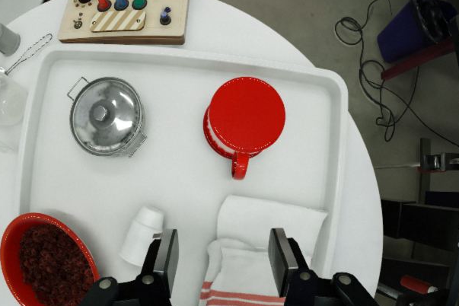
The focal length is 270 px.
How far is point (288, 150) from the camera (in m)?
0.344
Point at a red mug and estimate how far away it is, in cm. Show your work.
Location: (244, 124)
Edge pixels: (211, 98), (269, 146)
Size in pixels = √((269 - 211)² + (146 - 98)²) = 75 px
Real size ≈ 7.6 cm
Distance = focal length · real size / size in pixels = 270 · 7.6 / 75 = 27.4 cm
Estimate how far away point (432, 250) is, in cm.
105.7
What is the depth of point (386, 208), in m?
0.474
